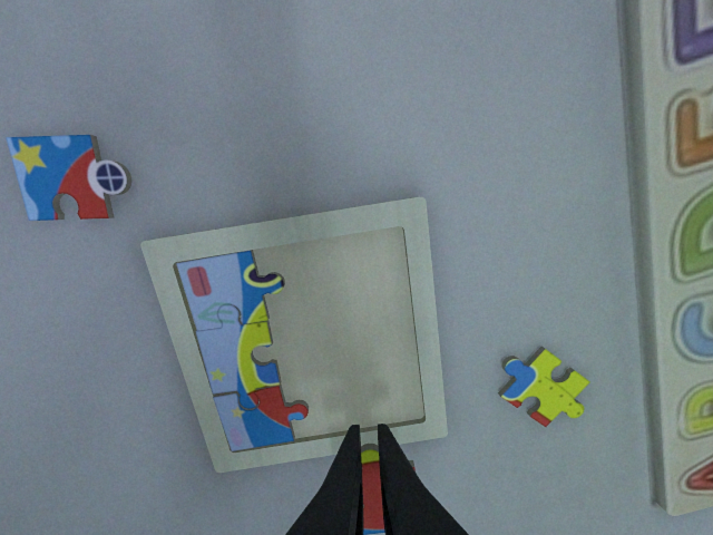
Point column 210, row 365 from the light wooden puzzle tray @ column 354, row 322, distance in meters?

0.061 m.

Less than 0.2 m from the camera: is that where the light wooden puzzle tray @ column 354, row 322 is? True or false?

True.

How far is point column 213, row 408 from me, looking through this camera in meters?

0.121 m.

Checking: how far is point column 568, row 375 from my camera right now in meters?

0.129 m.

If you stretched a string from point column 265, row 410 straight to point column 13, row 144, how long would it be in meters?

0.132 m.

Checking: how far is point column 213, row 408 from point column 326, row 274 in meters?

0.076 m.

